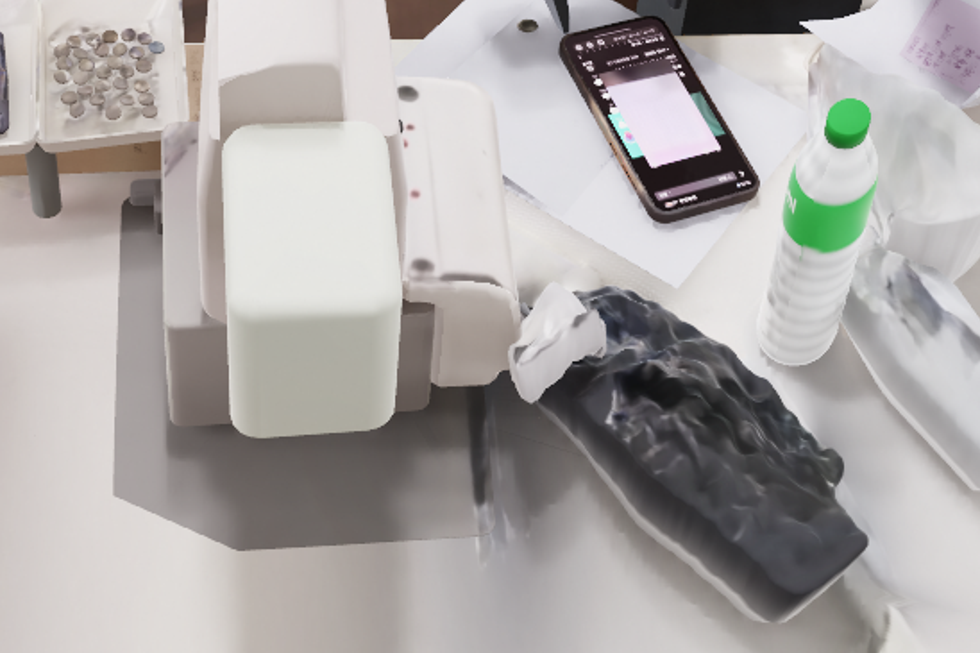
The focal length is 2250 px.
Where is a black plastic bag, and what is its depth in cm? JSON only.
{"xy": [703, 451], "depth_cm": 129.0}
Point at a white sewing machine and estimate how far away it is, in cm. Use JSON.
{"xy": [329, 385], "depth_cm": 110.6}
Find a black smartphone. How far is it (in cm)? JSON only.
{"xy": [646, 127], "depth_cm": 153.6}
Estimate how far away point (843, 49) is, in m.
1.58
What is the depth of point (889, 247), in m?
1.45
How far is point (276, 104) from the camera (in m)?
1.13
